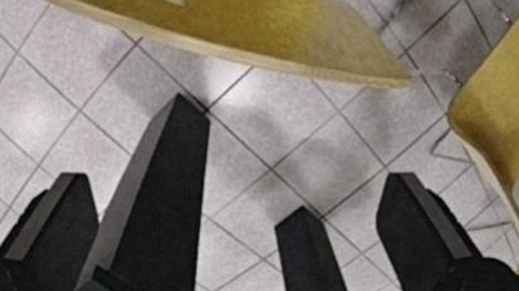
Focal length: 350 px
how far to strafe and how far to raise or lower to aim at the spot at pixel [280, 54] -> right by 27 millimeters, then up by 10 millimeters
Estimate the left/right move needed to align the gripper with the spot at pixel [137, 28]. -> left by 53 millimeters
would 80 millimeters of forward travel leave the gripper short of the spot at pixel [280, 54]
Yes or no? -> yes
What's the along-axis gap between the gripper tips and the spot at pixel [137, 28]? -> 104 millimeters
